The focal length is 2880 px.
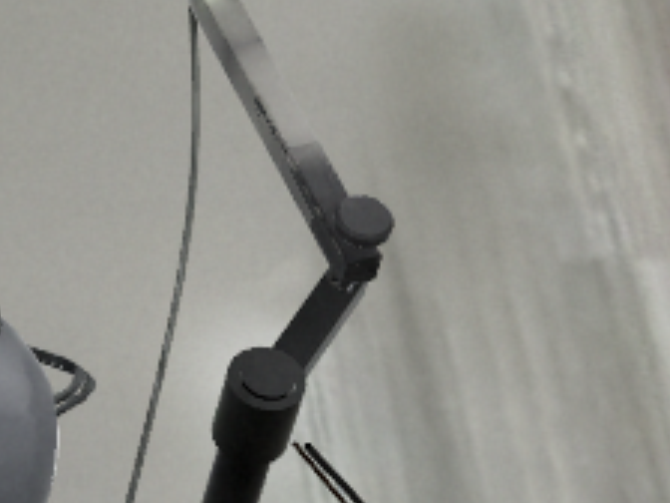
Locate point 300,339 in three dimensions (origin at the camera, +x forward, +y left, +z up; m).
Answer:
(1.421, 0.017, -0.043)

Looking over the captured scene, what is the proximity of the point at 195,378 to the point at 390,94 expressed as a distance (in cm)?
52.4

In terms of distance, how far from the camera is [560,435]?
3.155 metres

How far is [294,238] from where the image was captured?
326.8 centimetres

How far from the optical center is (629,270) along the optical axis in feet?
10.958

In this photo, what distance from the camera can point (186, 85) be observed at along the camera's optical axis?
339.4cm

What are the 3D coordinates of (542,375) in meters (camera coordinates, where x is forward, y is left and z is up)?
(3.207, -0.231, -0.138)

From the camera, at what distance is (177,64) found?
134.40 inches

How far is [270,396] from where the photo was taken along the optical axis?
1.373 meters

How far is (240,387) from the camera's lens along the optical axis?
137.7 cm

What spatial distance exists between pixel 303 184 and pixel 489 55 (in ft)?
6.884

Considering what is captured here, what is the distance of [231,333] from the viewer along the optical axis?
3155mm

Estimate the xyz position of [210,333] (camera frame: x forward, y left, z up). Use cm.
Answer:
(314.9, 13.6, -9.0)

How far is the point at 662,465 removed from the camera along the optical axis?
3.156 m
